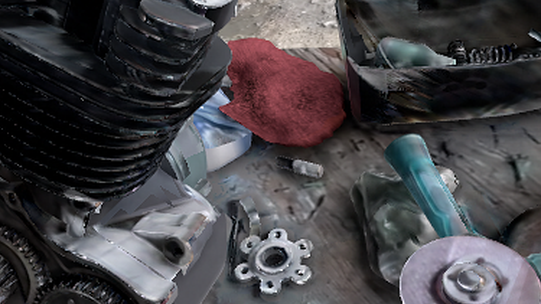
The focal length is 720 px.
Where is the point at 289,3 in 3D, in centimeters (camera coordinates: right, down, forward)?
(5.3, -44.8, 221.5)

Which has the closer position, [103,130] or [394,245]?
[103,130]

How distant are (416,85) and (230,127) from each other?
183 mm

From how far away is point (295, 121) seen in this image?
73.9 centimetres

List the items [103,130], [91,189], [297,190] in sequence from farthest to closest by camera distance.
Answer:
[297,190]
[91,189]
[103,130]

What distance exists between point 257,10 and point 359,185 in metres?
1.622

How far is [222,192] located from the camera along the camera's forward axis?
0.727 meters

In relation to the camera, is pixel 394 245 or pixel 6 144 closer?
pixel 6 144

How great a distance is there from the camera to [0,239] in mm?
483

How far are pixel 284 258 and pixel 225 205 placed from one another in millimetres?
97

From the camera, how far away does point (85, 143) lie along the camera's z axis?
0.444 meters

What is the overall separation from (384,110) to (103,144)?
0.362 metres

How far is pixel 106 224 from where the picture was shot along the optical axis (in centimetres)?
50.6

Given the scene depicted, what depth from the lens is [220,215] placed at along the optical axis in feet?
1.925

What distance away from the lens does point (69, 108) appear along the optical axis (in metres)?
0.413

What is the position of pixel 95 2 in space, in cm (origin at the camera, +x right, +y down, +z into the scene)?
(-10.5, -9.1, 42.8)

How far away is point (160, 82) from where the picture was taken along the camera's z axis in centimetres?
41.2
